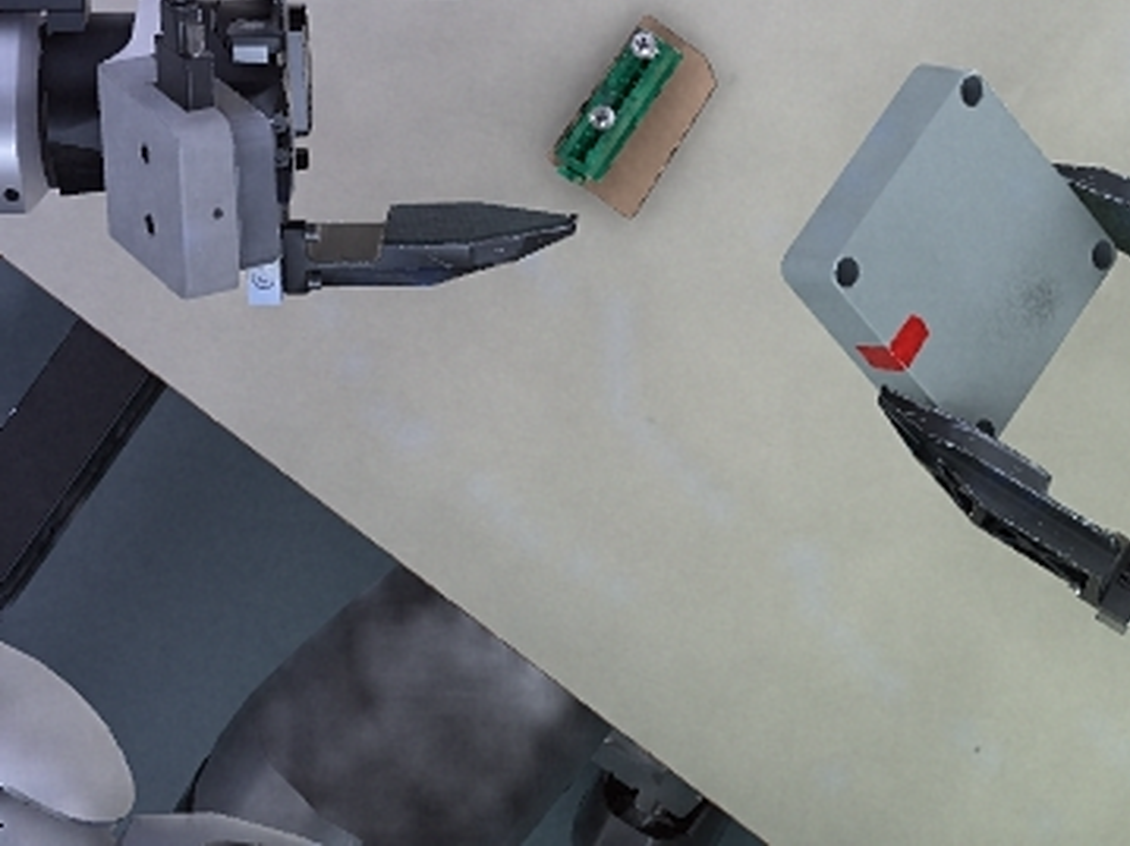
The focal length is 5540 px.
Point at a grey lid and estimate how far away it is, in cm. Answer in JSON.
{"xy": [974, 215], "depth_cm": 147.2}
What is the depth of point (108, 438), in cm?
234.3
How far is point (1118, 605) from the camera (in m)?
1.471
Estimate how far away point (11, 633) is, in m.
2.472
